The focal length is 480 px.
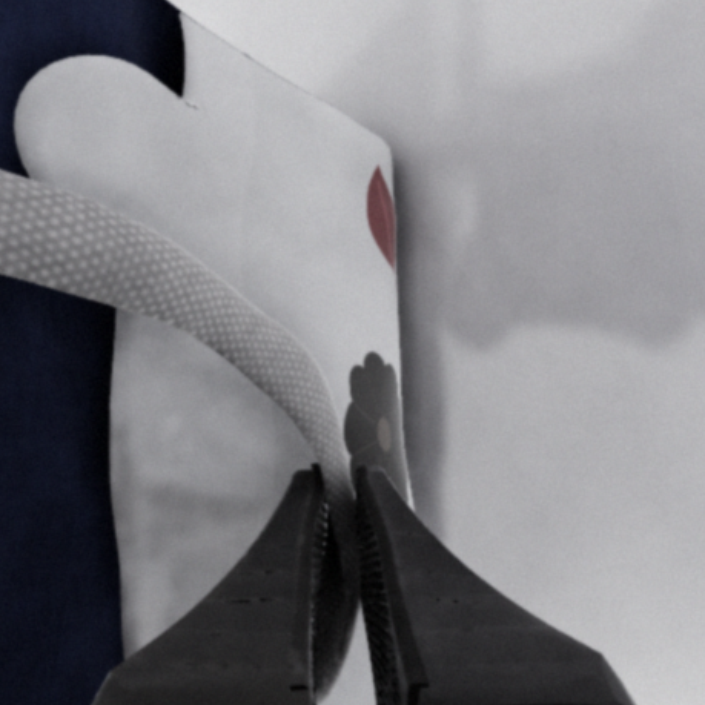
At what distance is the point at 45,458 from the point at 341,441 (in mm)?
57

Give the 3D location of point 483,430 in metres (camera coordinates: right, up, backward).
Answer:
(0.049, -0.029, -0.181)

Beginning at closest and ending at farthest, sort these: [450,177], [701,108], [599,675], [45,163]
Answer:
[599,675] < [45,163] < [701,108] < [450,177]

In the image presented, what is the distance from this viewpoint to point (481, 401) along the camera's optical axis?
182mm

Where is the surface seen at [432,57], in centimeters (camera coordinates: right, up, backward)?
(3.3, 12.1, -19.9)

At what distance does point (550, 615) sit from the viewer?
16.5 cm

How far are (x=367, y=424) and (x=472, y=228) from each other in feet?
0.289

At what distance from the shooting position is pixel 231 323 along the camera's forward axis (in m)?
0.090

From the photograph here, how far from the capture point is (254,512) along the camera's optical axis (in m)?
0.125

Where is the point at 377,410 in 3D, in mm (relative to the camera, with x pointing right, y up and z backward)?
(8, -20, -160)

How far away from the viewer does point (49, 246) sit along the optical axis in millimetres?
67

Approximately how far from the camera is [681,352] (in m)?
0.147

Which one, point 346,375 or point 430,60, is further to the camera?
point 430,60

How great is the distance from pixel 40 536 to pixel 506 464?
0.144 m

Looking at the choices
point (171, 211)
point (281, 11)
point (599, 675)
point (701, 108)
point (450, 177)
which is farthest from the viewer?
point (281, 11)

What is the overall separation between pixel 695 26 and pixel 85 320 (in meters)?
0.191

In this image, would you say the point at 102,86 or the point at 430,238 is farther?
the point at 430,238

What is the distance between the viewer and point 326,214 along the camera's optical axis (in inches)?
6.49

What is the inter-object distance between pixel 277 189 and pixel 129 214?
1.83 inches

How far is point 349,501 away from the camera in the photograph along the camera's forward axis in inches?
4.20

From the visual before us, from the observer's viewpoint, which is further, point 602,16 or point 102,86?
point 602,16

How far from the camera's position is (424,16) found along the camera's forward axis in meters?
0.202

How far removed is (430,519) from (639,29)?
0.184 m
